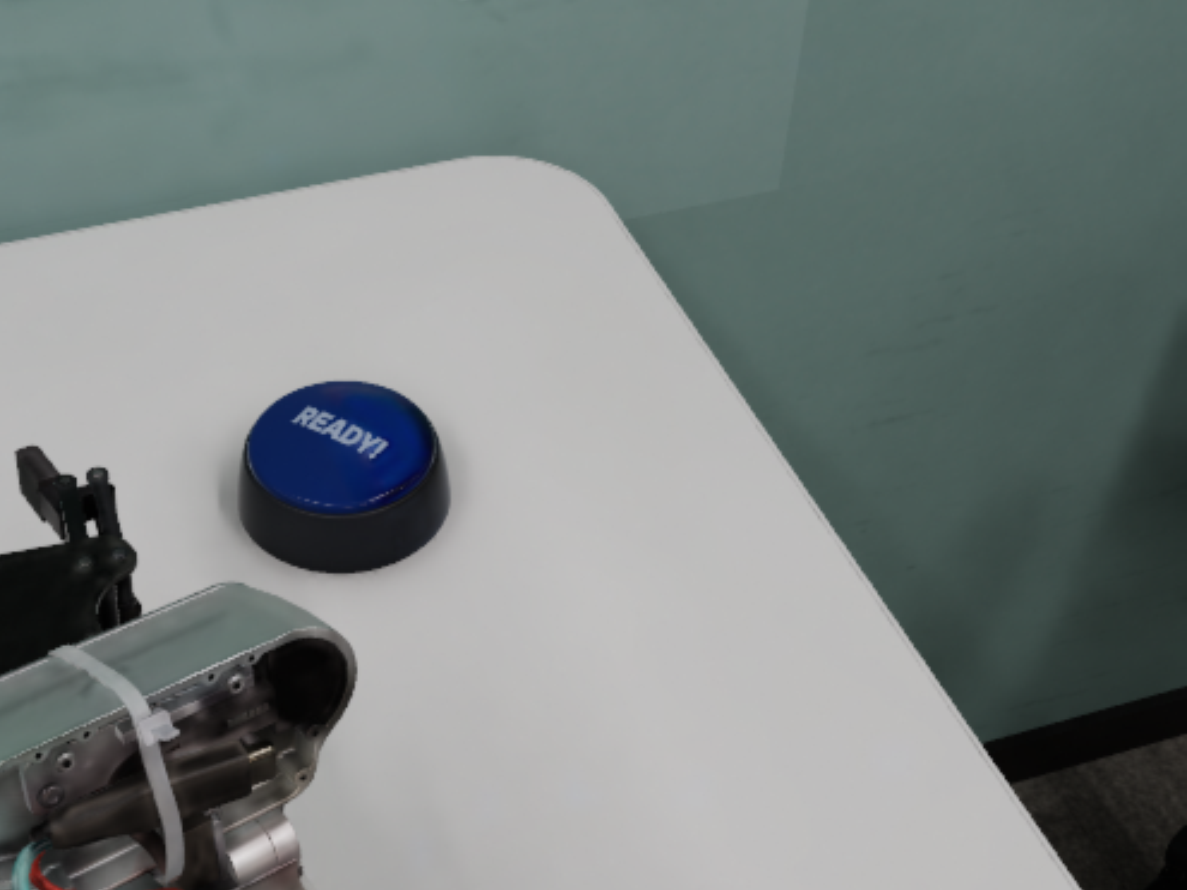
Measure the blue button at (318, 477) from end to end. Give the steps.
Actual size ≈ 8.4 cm
Edge pixels: (237, 477), (447, 477)
Size in pixels = 447 − 237 = 210 px
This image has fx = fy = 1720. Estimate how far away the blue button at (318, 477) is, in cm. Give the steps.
Depth = focal length × actual size ÷ size in pixels = 1720 × 8.4 ÷ 210 = 68.8 cm
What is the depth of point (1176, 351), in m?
1.186
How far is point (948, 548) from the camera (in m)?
1.261
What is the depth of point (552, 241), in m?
0.839
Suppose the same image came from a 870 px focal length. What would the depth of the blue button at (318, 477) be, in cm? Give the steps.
Depth = focal length × actual size ÷ size in pixels = 870 × 8.4 ÷ 210 = 34.8 cm
